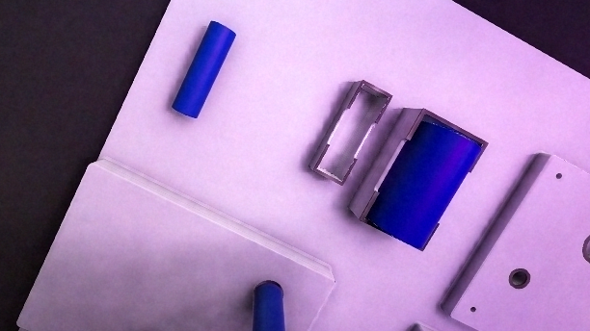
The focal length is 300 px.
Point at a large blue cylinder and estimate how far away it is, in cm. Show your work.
Location: (420, 208)
Edge pixels: (390, 234), (453, 129)
Size in the image = sqrt((453 - 390)^2 + (234 - 129)^2) = 122 px
True size: about 5.8 cm
Distance = focal length * true size / size in the image = 300 * 5.8 / 122 = 14.3 cm
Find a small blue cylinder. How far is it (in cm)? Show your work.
Location: (195, 82)
Edge pixels: (183, 113), (224, 25)
Size in the image = sqrt((224 - 183)^2 + (113 - 25)^2) = 97 px
True size: about 4.9 cm
Distance = focal length * true size / size in the image = 300 * 4.9 / 97 = 15.2 cm
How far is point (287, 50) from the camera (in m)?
0.163
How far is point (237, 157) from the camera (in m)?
0.170
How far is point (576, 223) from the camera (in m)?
0.168
